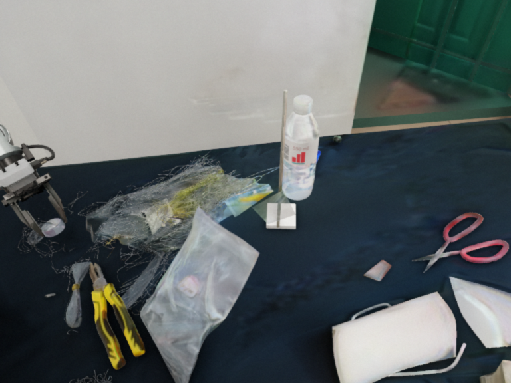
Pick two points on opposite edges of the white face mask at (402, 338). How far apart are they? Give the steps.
True size ≈ 18.6 cm
Edges: (333, 353), (456, 328)
Size in pixels = √((456 - 333)² + (353 - 328)²) = 126 px
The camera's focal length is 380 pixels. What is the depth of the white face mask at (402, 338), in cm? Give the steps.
Depth = focal length · true size / size in pixels = 380 · 18.6 / 126 = 56.1 cm
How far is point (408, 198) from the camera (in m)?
0.774
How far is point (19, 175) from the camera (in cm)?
58.7
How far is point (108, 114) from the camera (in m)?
1.763
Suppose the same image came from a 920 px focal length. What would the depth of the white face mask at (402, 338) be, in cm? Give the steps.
Depth = focal length · true size / size in pixels = 920 · 18.6 / 126 = 135.8 cm
